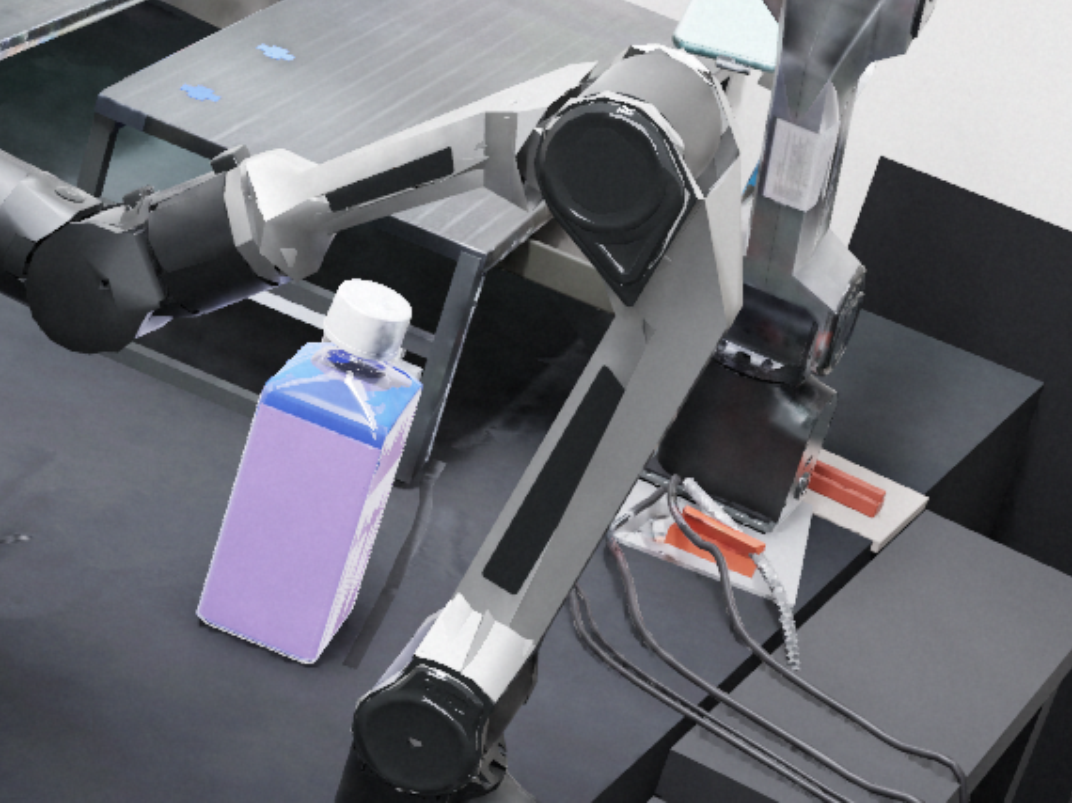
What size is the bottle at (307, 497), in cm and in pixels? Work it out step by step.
Physical size ≈ 16.3 cm
Edge pixels: (261, 645), (353, 353)
Size in pixels = √((353 − 261)² + (645 − 353)²) = 306 px
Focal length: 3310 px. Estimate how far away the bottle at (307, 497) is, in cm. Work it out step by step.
Distance from the camera = focal length × physical size ÷ size in pixels = 3310 × 16.3 ÷ 306 = 176.3 cm
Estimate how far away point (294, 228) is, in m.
1.43
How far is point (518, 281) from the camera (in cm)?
227.9
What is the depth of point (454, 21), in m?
2.24
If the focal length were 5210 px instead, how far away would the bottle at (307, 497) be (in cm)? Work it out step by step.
Distance from the camera = focal length × physical size ÷ size in pixels = 5210 × 16.3 ÷ 306 = 277.5 cm
